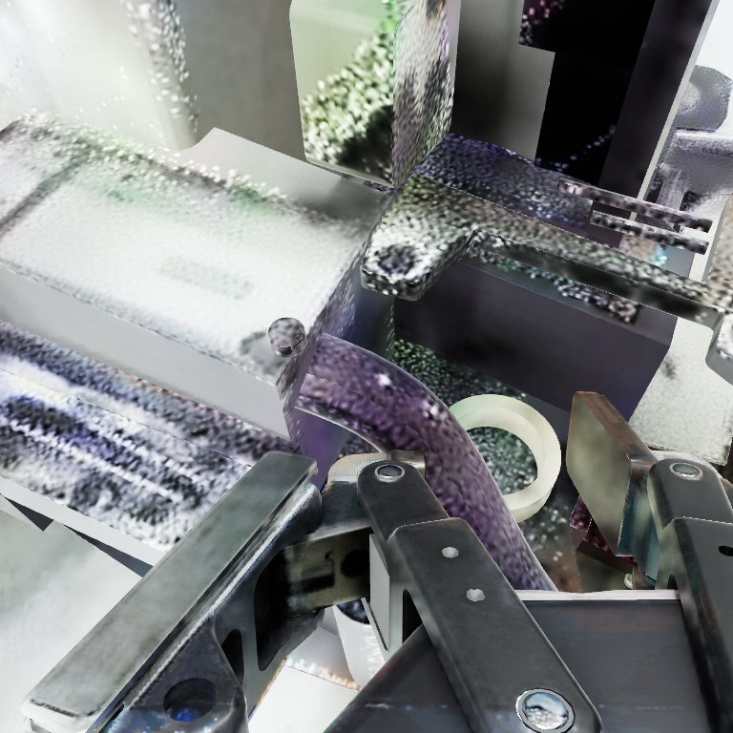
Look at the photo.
For the TCP to reach the spot at 154,198, what translation is needed in the TCP frame? Tell me briefly. Answer: 3.1 inches to the left, 2.1 inches up and 0.2 inches forward to get there.
How far does the spot at 562,58 sit from the gripper fingertips? Tell me briefly. Answer: Something like 3.5 inches.
Which way is the spot at 3,6 from the gripper, left or right? Tell me briefly. Answer: The answer is left.
Up or down in the image to point at the spot at 3,6? Tell me briefly. Answer: It has to go up to point at the spot at 3,6.
